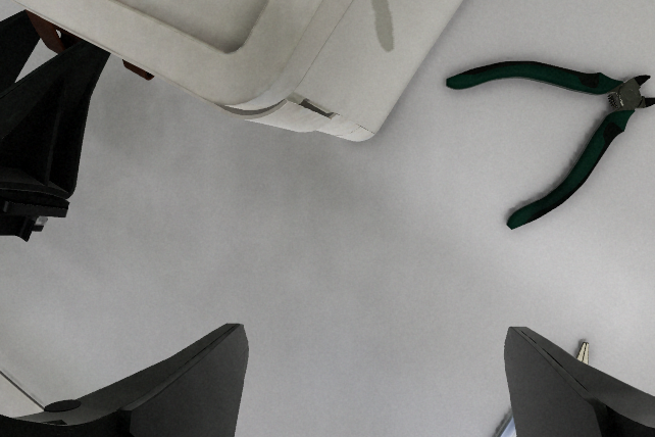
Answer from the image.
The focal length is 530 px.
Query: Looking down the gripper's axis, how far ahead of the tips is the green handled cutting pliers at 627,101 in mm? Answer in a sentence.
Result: Along where the gripper points, the separation between its tips and the green handled cutting pliers at 627,101 is 249 millimetres.
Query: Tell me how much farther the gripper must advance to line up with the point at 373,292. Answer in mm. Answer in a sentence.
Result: Measured along the approach axis, the fingertips are short of the point at 373,292 by 176 millimetres.
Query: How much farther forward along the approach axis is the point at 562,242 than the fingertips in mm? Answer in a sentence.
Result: In the pointing direction, the distance still to close between the jaws and the point at 562,242 is 193 millimetres.
